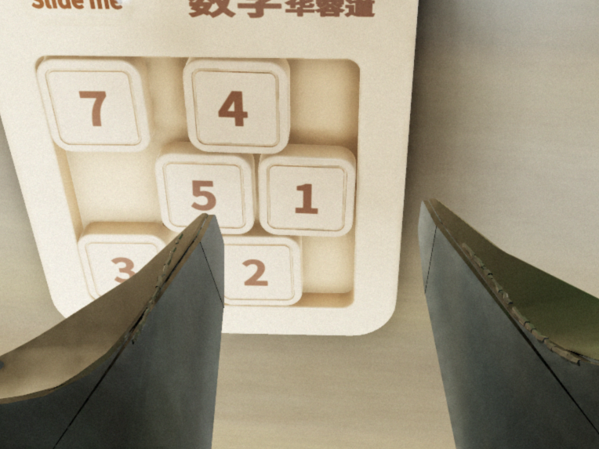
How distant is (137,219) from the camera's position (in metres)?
0.239

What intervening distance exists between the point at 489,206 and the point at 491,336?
14.4cm

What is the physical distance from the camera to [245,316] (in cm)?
25.0

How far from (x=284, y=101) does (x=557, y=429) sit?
5.66 inches

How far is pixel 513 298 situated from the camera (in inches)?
3.59

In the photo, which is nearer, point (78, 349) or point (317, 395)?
point (78, 349)

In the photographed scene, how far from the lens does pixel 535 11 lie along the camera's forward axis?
0.649ft

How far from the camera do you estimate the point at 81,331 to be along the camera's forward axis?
92mm

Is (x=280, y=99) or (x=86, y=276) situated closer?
(x=280, y=99)

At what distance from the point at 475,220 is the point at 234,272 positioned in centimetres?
7.8

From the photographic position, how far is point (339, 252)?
9.52 inches

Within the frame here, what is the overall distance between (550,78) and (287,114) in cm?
7.4

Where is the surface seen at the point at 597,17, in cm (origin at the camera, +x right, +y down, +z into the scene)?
(7.9, -5.5, 19.8)

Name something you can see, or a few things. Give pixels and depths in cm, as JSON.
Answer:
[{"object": "beige block", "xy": [219, 94], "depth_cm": 20.3}]

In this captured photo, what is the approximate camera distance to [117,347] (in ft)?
0.285

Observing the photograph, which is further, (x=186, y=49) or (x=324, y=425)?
(x=324, y=425)

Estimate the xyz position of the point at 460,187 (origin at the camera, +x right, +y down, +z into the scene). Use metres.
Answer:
(0.050, -0.011, 0.231)

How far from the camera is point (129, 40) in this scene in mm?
196
